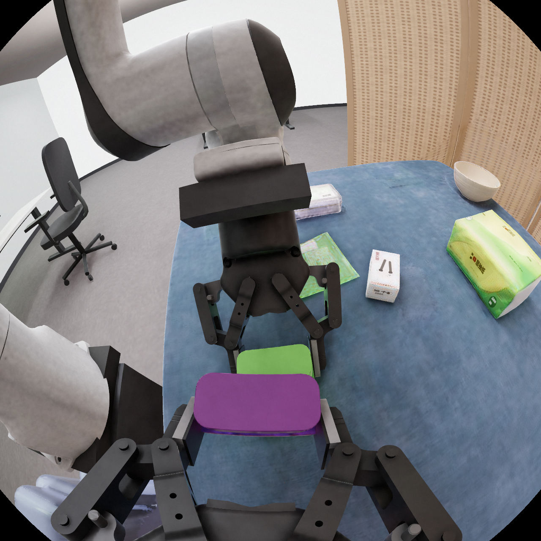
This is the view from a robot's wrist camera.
From where this photo was taken, how far away is the purple block near (277,405) (cm)? Reply in plain English.
From where the picture was taken, the purple block near (277,405) is about 10.0 centimeters away.
Which of the spot at (474,224) and the beige bowl near (475,182) is at the greater distance from the camera? Reply in plain English.
Of the spot at (474,224) and the beige bowl near (475,182), the one sitting further away is the beige bowl near (475,182).
The spot at (325,311) or the spot at (62,202), farther from camera? Reply in plain English.
Comparing the spot at (62,202) and the spot at (325,311), the more distant object is the spot at (62,202).
Report the point-to-point distance between the beige bowl near (475,182) and the purple block near (277,405). Answer in cm. Reply in plain English.
Between the beige bowl near (475,182) and the purple block near (277,405), the distance is 52.0 centimeters.
What's the range from the camera to the spot at (245,371) (cm)? Reply in plain English.
Along the camera's viewing axis, the spot at (245,371) is 18.0 centimeters out.
How far back from the spot at (228,36) is the spot at (339,387) along the optical axis (cm)? Reply in plain English.
Relative to the spot at (228,36), the spot at (339,387) is further back by 10.8 centimeters.
